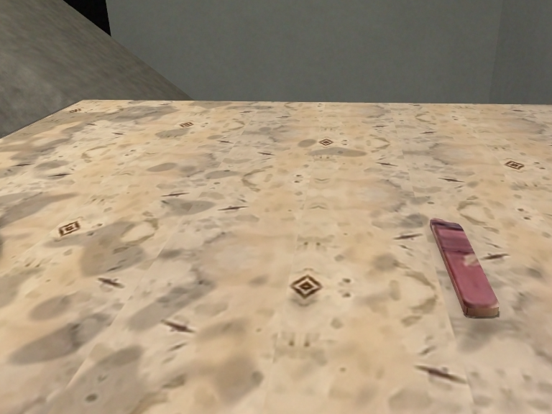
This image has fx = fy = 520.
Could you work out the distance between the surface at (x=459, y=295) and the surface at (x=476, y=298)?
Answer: 0.7 cm
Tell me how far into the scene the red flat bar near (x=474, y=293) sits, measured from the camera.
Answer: 22.4 cm
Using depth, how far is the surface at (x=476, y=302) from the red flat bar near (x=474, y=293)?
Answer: 0.7 cm
